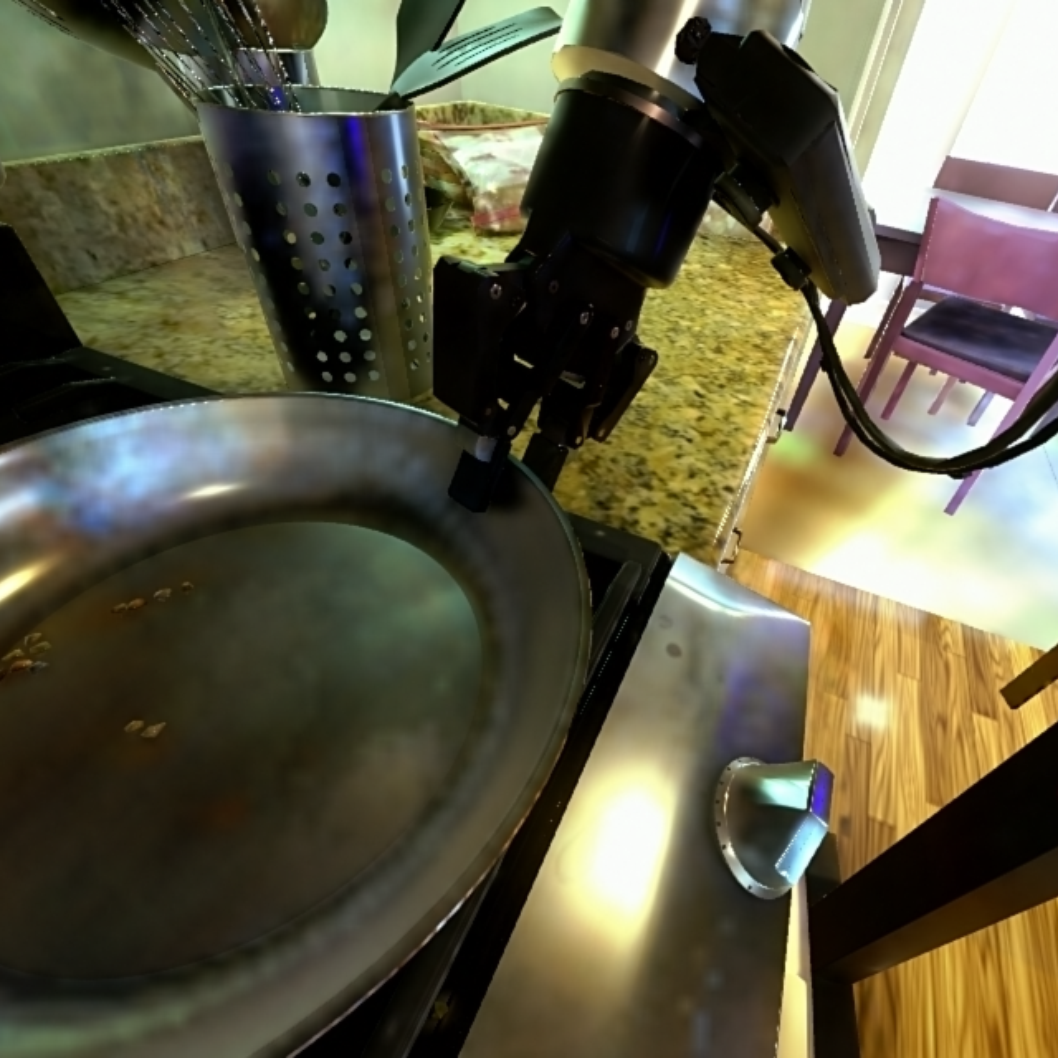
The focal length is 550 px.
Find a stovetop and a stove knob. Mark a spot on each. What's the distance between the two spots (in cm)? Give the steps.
Stovetop: pixel (129, 377), depth ≈ 38.7 cm
Stove knob: pixel (757, 812), depth ≈ 21.1 cm
Gap in the image plane ≈ 44.4 cm
Depth gap = 38.7 - 21.1 = 17.6 cm
Distance = √(gap in the image plane² + depth gap²) = √(44.4² + 17.6²) = 47.8 cm
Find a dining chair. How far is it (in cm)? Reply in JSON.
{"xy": [1019, 367], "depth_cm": 161.0}
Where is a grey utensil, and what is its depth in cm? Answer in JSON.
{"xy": [448, 63], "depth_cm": 32.4}
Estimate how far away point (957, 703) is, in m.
1.344
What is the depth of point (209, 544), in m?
0.269
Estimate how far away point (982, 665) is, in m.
1.436
